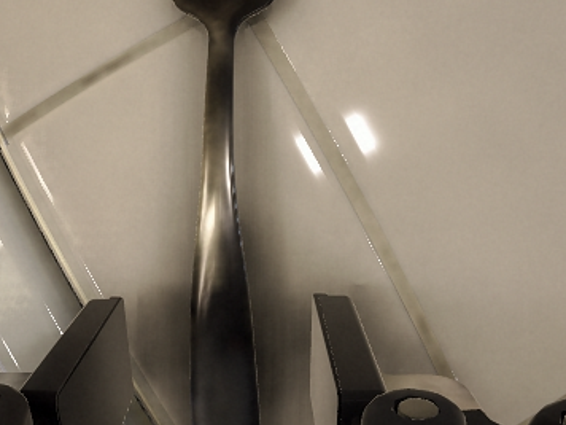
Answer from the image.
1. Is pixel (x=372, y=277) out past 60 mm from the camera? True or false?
true
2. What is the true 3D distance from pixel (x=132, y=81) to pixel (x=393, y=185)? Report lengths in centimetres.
5.6 cm
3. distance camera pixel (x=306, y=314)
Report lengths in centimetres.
11.4 cm
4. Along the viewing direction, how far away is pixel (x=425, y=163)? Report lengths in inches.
4.5 in
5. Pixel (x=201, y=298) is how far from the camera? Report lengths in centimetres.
10.3 cm
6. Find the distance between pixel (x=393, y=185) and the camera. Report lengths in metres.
0.114 m
